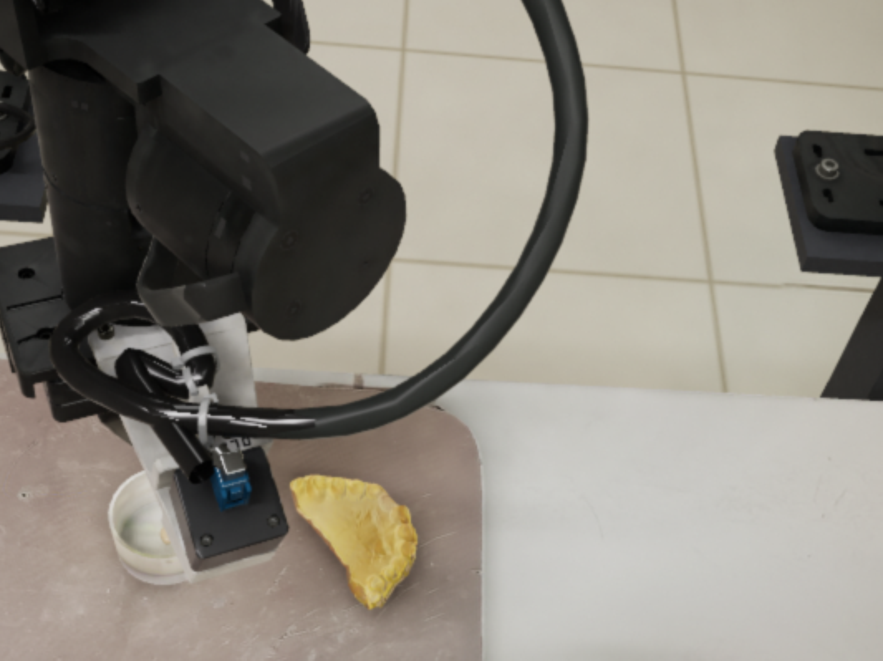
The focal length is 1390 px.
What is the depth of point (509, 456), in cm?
64.6
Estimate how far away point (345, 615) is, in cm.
58.2
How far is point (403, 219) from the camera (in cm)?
40.4
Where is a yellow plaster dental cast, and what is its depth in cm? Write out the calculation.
Location: (373, 525)
Endpoints: (330, 477), (400, 580)
Apparent size = sqrt((400 - 330)^2 + (580 - 477)^2) = 125 px
Real size ≈ 5.4 cm
Depth = focal length * real size / apparent size = 1390 * 5.4 / 125 = 60.0 cm
